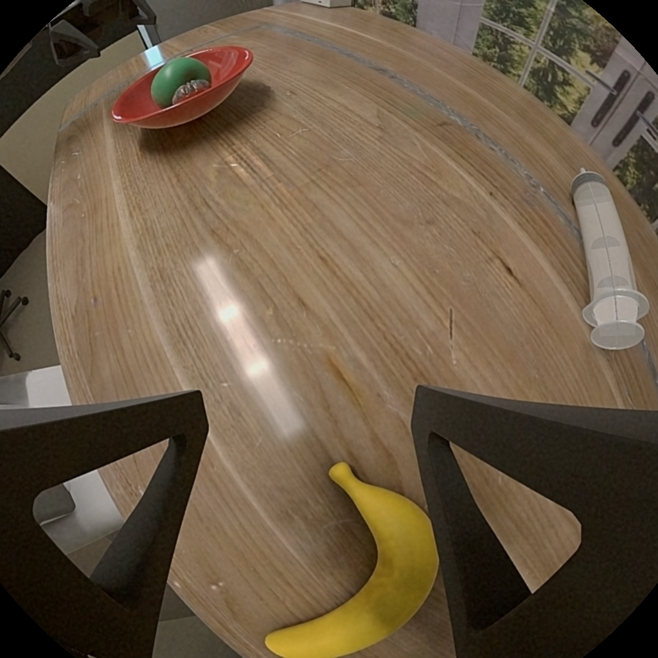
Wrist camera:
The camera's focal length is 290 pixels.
Prompt: Roughly how far is the red bowl near (141, 103) from the yellow banana near (406, 554) in the actual scene, in cm?
Response: The red bowl near (141, 103) and the yellow banana near (406, 554) sit about 47.2 centimeters from each other.

Prompt: Quick one: depth of the syringe near (592, 195), in cm?
Response: Looking through the camera, the syringe near (592, 195) is about 17.1 centimeters away.

Prompt: Is the yellow banana near (406, 554) in front of the red bowl near (141, 103), as seen from the camera? (yes/no)
Response: yes

Prompt: depth of point (207, 162)
I need it in cm.
Response: The camera sees point (207, 162) at a depth of 21.6 centimeters.

Prompt: Estimate the camera's range to point (216, 307). I need it in cm.
Response: The range from the camera to point (216, 307) is 18.0 centimeters.

Prompt: So how far away from us is point (74, 173) in this picture, in cm?
Response: The range from the camera to point (74, 173) is 22.8 centimeters.

Prompt: In this photo, does point (378, 508) lie less than 30 centimeters from the point the shot was taken from? (yes/no)
Response: yes

Prompt: Give me the direct distance from point (369, 245) to point (378, 508). I need it in cm.
Response: The straight-line distance between point (369, 245) and point (378, 508) is 16.5 centimeters.

